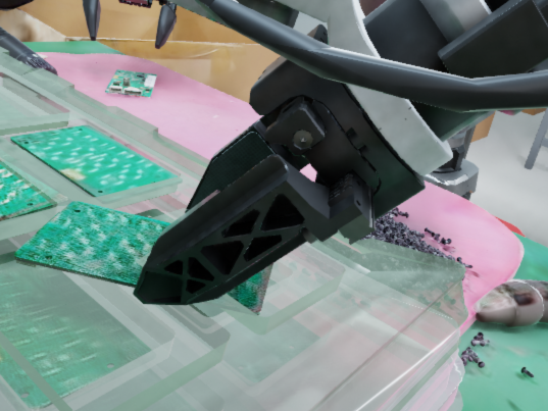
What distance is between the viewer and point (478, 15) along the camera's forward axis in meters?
0.136

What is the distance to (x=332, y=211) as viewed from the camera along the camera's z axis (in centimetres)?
15.4

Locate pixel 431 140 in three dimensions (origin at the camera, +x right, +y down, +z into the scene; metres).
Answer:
(0.047, -0.020, 0.155)

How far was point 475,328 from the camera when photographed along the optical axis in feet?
1.048

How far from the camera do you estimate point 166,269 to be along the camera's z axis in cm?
17.5

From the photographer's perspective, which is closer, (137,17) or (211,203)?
(211,203)

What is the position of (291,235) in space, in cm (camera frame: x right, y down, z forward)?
(0.5, 0.9, 15.5)

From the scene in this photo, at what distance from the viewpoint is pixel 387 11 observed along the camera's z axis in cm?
15.9

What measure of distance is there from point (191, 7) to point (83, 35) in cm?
131.4

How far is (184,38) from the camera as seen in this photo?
1.481 m

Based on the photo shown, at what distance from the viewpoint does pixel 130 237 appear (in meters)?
0.228

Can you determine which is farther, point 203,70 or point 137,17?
point 137,17

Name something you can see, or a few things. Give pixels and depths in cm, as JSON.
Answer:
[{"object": "green circuit board", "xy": [101, 171], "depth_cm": 28.7}]

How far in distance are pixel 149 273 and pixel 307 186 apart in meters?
0.065

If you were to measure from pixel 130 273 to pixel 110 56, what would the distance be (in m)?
0.596

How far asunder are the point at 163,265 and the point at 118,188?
0.113 meters

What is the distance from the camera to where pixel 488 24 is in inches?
5.11

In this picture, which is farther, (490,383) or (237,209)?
(490,383)
